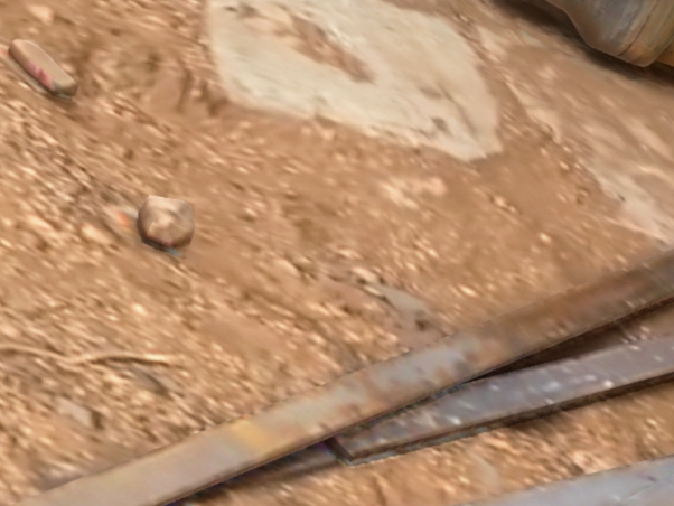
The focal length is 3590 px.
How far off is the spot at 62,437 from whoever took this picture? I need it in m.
approx. 1.12 m

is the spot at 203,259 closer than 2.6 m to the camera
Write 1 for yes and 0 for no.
1

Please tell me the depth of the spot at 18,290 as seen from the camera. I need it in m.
approx. 1.18 m

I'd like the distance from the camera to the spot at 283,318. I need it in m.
approx. 1.25 m

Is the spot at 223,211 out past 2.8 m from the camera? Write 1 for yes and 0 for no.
0

